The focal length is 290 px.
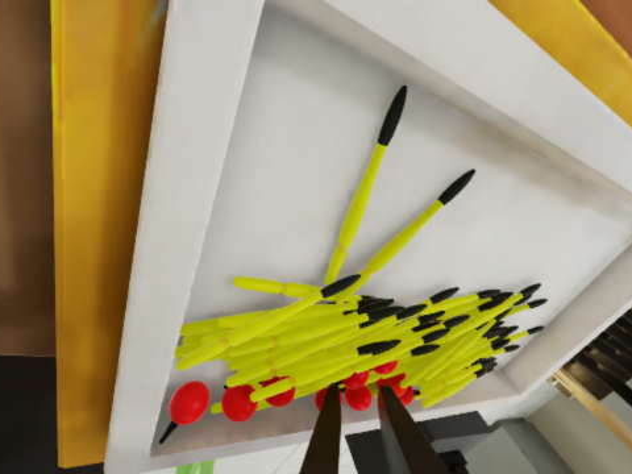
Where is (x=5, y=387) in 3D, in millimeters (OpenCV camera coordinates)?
(-188, 91, 177)

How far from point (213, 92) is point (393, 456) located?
4.55 inches

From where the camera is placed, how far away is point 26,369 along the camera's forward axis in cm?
18.9

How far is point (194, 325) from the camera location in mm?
86

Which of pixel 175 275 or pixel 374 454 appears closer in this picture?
pixel 175 275

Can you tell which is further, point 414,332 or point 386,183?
point 414,332

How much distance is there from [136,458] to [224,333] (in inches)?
1.84

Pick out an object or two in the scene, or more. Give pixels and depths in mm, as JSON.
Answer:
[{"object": "yellow stick", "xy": [350, 219], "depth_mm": 81}]

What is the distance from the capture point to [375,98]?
0.221 feet

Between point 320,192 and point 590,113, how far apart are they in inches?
2.59

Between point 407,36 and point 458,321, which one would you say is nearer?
point 407,36

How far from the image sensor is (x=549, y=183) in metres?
0.104

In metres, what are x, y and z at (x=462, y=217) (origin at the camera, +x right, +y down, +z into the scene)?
(0.051, -0.007, 0.100)

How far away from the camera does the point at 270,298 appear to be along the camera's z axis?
0.304 ft

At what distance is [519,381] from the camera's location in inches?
7.39

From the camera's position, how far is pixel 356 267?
0.319 ft

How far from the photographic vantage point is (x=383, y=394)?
4.24 inches

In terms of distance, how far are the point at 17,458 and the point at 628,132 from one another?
294 mm
